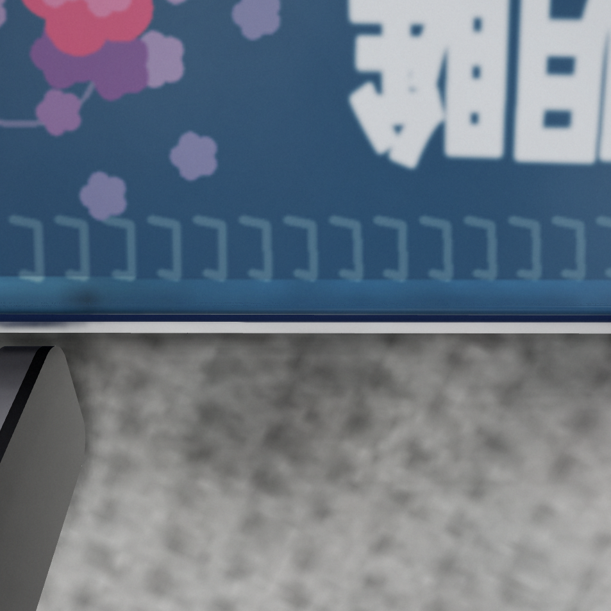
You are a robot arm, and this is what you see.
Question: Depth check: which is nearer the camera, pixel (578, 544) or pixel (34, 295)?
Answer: The nearer to the camera, of pixel (578, 544) and pixel (34, 295), is pixel (34, 295).

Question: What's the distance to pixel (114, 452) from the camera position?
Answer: Along the camera's viewing axis, pixel (114, 452) is 0.110 m out.

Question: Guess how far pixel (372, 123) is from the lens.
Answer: Pixel (372, 123) appears at a camera distance of 0.066 m.

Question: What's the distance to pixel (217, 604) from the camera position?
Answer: Along the camera's viewing axis, pixel (217, 604) is 0.113 m out.

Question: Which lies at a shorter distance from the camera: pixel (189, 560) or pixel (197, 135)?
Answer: Between pixel (189, 560) and pixel (197, 135), the one more in the foreground is pixel (197, 135).

